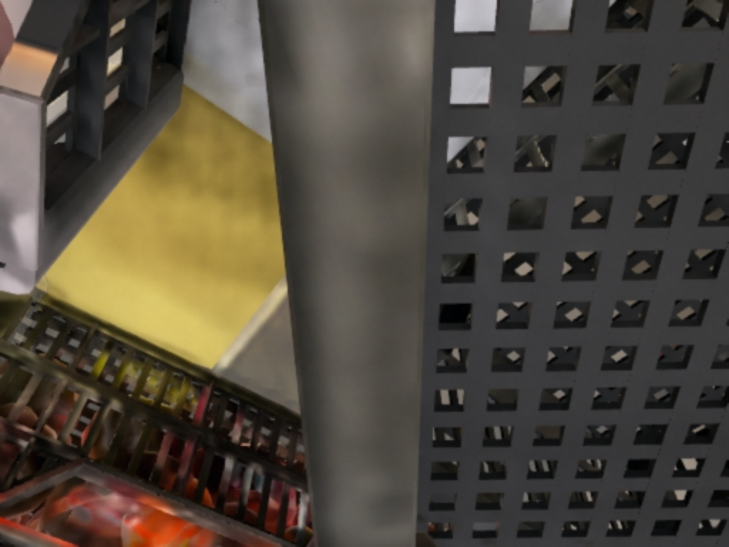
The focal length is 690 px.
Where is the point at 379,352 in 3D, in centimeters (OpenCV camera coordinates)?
(0.1, 0.7, 5.8)

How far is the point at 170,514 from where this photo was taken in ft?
1.198

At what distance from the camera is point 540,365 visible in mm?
187

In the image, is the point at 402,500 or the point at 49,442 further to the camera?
the point at 49,442

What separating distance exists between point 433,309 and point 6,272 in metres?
0.114

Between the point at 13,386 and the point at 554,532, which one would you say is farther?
the point at 13,386

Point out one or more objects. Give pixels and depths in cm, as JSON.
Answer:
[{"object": "black crates", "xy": [218, 522], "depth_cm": 35.7}, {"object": "black crate", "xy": [353, 238], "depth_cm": 5.2}]

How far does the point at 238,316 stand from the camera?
0.405 m

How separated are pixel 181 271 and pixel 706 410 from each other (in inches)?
11.01

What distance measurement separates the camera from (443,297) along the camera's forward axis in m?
0.174

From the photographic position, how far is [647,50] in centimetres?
13.8

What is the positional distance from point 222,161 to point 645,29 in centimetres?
24.8

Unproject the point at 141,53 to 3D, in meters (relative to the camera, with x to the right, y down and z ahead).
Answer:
(-0.077, -0.076, 0.238)

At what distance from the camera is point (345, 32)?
43 mm

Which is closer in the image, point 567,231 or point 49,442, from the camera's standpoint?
point 567,231

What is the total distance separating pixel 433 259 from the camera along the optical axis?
167 mm

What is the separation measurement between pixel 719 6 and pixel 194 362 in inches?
12.98

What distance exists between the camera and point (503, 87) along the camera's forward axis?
0.143m
